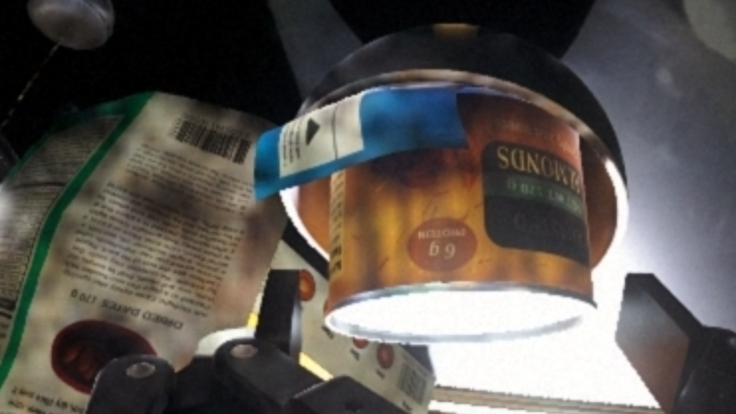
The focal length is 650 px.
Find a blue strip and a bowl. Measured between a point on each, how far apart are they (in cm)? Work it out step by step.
Blue strip: at (324, 133), depth ≈ 16.3 cm
Bowl: at (425, 60), depth ≈ 16.1 cm
Difference across the image ≈ 3.3 cm
Depth difference = 16.3 − 16.1 = 0.2 cm
Total distance = √(difference across the image² + depth difference²) = √(3.3² + 0.2²) = 3.3 cm
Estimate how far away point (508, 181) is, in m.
0.170
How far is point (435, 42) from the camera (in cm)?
16.6
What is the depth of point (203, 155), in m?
0.254
